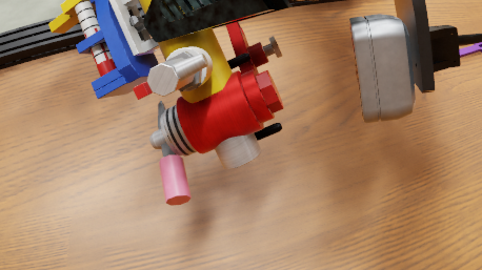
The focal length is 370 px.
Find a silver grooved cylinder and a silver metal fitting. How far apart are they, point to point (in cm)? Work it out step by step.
Silver grooved cylinder: at (176, 137), depth ≈ 17.8 cm
Silver metal fitting: at (168, 73), depth ≈ 12.5 cm
Difference in the image plane ≈ 2.6 cm
Depth difference = 17.8 - 12.5 = 5.3 cm
Straight-line distance = √(difference in the image plane² + depth difference²) = √(2.6² + 5.3²) = 5.9 cm
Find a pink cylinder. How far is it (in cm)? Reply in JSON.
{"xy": [178, 182], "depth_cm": 17.3}
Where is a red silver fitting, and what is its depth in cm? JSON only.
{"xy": [254, 84], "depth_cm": 17.2}
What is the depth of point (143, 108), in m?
0.313
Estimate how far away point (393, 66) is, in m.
0.132
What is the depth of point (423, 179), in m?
0.268
